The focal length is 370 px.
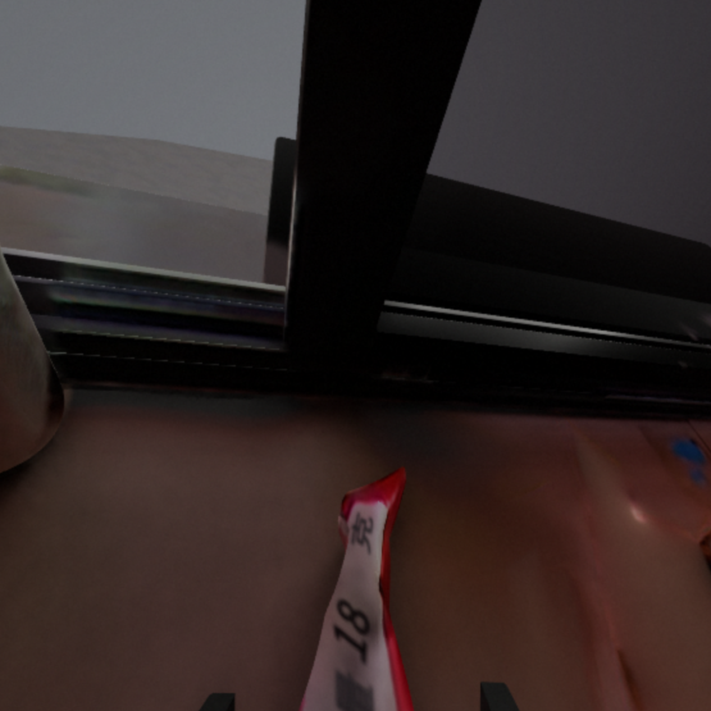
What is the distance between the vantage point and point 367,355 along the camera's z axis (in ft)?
0.850

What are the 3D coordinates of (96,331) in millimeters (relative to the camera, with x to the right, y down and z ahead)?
(-147, -11, 226)

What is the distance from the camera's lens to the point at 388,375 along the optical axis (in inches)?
10.71

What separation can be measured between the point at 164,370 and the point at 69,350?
5.3 centimetres

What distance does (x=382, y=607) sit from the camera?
0.422ft

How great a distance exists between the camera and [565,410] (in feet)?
0.957

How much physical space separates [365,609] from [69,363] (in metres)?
0.212

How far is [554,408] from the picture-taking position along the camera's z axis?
0.942 ft

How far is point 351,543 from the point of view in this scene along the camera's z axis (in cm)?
14.3

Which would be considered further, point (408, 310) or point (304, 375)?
point (408, 310)

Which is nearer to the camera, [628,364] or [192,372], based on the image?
[192,372]

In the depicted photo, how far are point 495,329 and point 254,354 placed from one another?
17.7cm

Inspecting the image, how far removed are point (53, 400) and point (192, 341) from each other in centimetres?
7.5

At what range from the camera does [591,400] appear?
0.988 ft

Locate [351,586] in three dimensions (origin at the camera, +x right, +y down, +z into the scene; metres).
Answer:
(-0.001, 0.090, 0.131)

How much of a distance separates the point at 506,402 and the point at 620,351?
0.377ft

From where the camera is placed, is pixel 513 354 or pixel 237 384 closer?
pixel 237 384

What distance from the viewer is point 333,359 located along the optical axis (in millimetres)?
256

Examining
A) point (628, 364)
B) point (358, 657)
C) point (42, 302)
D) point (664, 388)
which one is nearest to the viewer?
point (358, 657)

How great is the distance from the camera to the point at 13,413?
0.162m

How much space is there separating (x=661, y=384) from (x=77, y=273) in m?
0.465

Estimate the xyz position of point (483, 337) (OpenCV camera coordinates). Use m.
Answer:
(0.096, -0.011, 0.268)

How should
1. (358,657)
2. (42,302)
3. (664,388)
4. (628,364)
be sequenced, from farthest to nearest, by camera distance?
1. (664,388)
2. (628,364)
3. (42,302)
4. (358,657)
